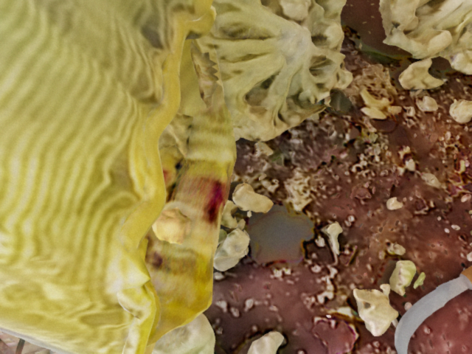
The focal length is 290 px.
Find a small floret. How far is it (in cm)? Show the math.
Position in the image: (404, 279)
Edge pixels: (395, 291), (409, 260)
Size in pixels = √((409 - 395)² + (291 - 260)²) = 34 px
Physical size ≈ 3.2 cm
Distance = focal length × physical size / size in pixels = 290 × 3.2 / 34 = 27.3 cm
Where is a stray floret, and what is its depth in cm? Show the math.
Position in the image: (416, 73)
Edge pixels: (413, 62), (424, 89)
Size in pixels = √((424 - 413)² + (89 - 62)²) = 29 px
Physical size ≈ 3.4 cm
Distance = focal length × physical size / size in pixels = 290 × 3.4 / 29 = 34.0 cm
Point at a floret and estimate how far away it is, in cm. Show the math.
Position in the image: (380, 310)
Edge pixels: (360, 317), (387, 298)
Size in pixels = √((387 - 360)² + (317 - 298)²) = 33 px
Physical size ≈ 2.9 cm
Distance = focal length × physical size / size in pixels = 290 × 2.9 / 33 = 25.5 cm
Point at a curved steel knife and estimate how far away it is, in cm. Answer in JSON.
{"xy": [414, 322], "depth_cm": 25.8}
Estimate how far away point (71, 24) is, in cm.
14.2
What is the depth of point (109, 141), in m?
0.135
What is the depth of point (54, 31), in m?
0.129
